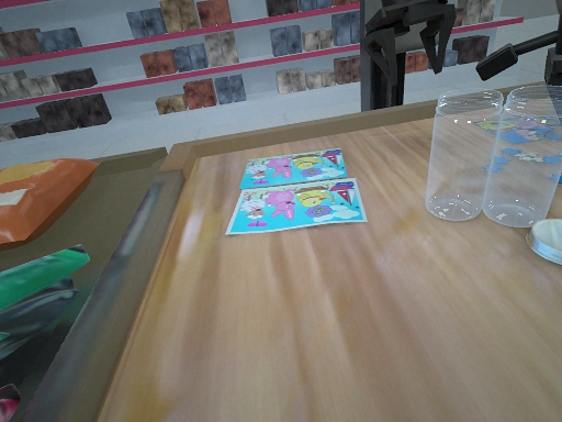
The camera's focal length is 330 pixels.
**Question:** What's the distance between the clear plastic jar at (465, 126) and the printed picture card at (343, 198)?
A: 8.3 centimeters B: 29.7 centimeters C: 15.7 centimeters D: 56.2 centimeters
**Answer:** C: 15.7 centimeters

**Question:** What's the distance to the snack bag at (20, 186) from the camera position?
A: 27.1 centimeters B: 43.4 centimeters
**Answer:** B: 43.4 centimeters

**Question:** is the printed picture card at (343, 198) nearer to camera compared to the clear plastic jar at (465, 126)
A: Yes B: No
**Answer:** B: No

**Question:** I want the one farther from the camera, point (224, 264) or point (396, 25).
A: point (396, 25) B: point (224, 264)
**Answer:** A: point (396, 25)

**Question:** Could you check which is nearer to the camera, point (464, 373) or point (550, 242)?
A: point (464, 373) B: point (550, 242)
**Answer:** A: point (464, 373)

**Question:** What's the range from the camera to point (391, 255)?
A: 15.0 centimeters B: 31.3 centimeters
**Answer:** B: 31.3 centimeters

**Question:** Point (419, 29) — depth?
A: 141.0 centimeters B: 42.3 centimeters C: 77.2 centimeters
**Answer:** C: 77.2 centimeters

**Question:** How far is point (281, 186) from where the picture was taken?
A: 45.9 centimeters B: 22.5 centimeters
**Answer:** A: 45.9 centimeters

